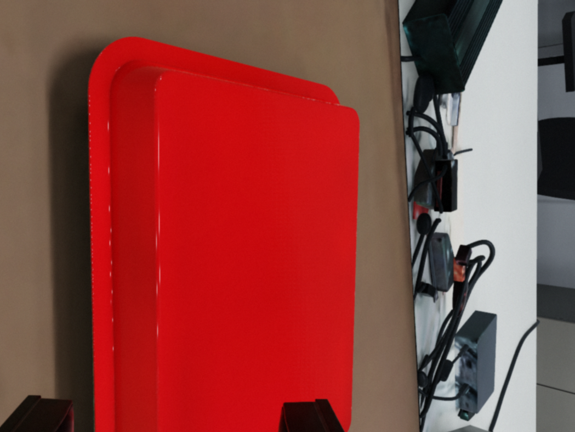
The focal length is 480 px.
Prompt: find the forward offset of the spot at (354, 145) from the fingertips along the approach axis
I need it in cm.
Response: 24.7 centimeters

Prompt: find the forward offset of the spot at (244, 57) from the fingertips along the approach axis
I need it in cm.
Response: 24.4 centimeters

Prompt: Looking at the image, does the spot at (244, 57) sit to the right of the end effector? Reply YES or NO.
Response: YES

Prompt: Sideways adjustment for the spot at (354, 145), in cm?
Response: right: 12.8 centimeters

